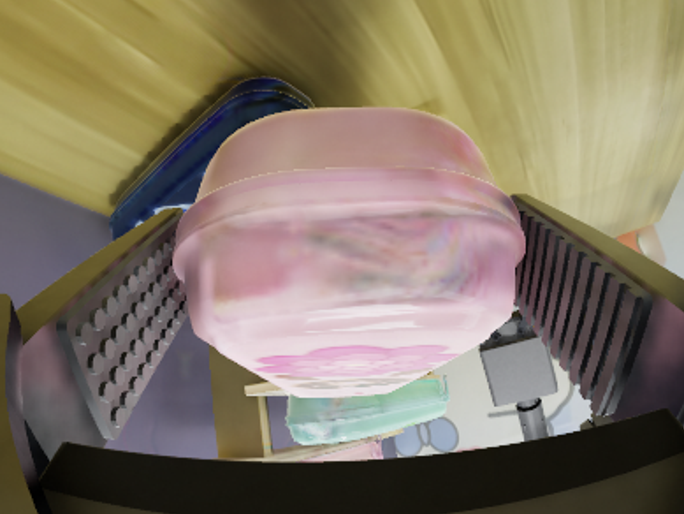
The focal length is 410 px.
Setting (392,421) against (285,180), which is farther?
(392,421)

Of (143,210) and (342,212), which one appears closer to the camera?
(342,212)

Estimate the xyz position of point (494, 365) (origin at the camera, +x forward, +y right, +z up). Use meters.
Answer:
(0.522, 0.209, -0.148)

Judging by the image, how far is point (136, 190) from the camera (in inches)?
11.21

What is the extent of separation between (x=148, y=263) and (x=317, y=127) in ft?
0.130

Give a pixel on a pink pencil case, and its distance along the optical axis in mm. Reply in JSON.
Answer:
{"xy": [359, 233], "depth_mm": 62}

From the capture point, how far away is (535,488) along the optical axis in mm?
22

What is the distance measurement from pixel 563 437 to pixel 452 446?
794 millimetres

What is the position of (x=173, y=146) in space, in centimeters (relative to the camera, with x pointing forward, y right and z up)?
(26.4, -11.8, 7.7)

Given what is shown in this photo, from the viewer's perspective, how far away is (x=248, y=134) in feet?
0.244

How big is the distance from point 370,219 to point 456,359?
29.07 inches

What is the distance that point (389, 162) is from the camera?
0.067 meters

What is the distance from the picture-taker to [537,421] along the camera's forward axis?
0.519 m

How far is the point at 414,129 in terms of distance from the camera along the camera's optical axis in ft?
0.235

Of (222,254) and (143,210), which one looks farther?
(143,210)

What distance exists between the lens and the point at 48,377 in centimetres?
4.2

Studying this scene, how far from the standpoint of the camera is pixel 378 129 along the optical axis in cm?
7.1

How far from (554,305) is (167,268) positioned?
0.076 meters
